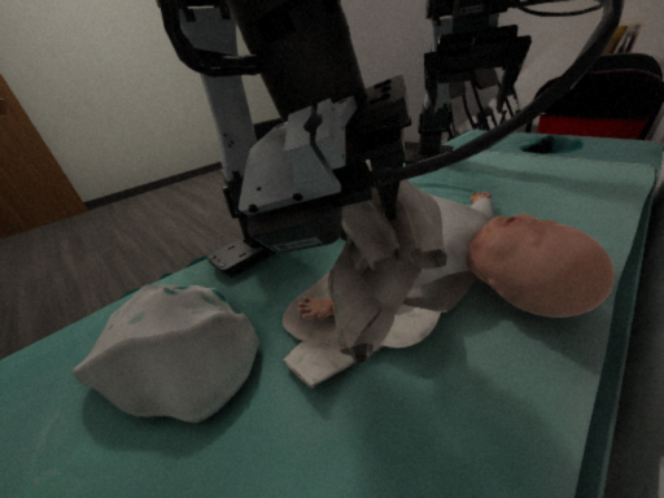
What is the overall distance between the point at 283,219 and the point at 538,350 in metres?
0.337

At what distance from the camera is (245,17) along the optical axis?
0.138m

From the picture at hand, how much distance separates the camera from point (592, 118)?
1299 millimetres

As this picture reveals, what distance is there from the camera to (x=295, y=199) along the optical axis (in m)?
0.120

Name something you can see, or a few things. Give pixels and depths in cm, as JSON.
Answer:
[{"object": "baby doll", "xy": [557, 285], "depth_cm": 28.9}]

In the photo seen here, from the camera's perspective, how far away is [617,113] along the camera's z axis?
120.7 cm

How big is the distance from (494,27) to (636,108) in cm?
133.5

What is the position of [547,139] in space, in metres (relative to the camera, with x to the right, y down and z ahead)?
(0.799, -0.406, 1.027)

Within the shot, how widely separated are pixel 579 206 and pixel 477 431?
54.4cm

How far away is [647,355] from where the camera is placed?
1.320ft

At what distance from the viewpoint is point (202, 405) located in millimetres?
272

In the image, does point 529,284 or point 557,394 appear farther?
point 529,284

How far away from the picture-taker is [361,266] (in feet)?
0.830

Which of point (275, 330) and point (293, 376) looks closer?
point (293, 376)

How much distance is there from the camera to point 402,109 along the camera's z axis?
5.77 inches

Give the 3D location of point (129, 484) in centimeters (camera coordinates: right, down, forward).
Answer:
(-17.9, 20.7, 24.4)

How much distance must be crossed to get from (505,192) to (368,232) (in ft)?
1.950
